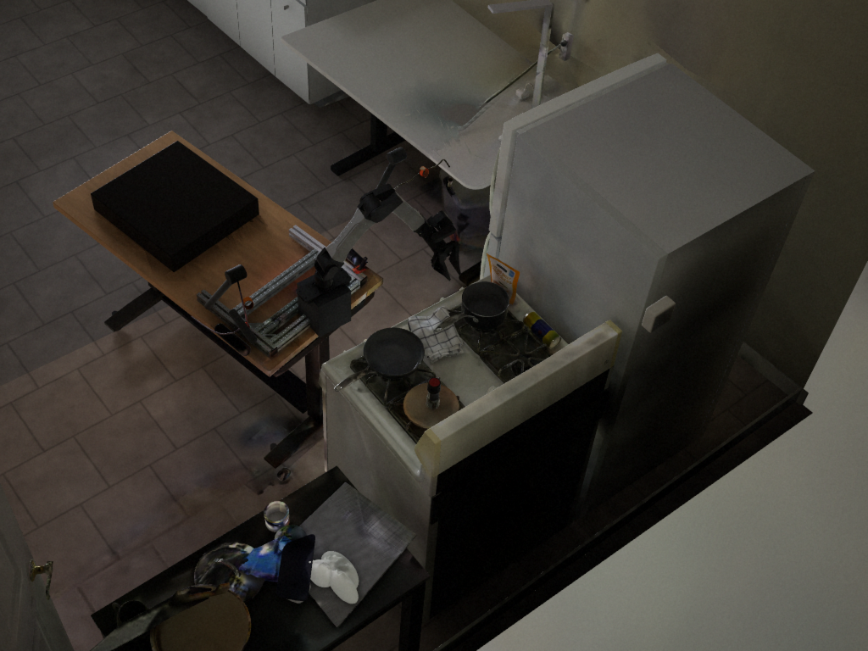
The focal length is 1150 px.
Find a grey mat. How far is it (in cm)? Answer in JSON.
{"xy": [340, 532], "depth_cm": 367.5}
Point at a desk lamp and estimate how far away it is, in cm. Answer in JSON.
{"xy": [519, 4], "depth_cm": 455.1}
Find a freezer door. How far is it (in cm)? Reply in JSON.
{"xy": [511, 136], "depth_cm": 380.1}
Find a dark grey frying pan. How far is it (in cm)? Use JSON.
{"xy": [393, 346], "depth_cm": 392.4}
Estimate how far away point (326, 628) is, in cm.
347.3
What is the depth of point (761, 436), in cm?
493.7
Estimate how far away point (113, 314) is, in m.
5.020
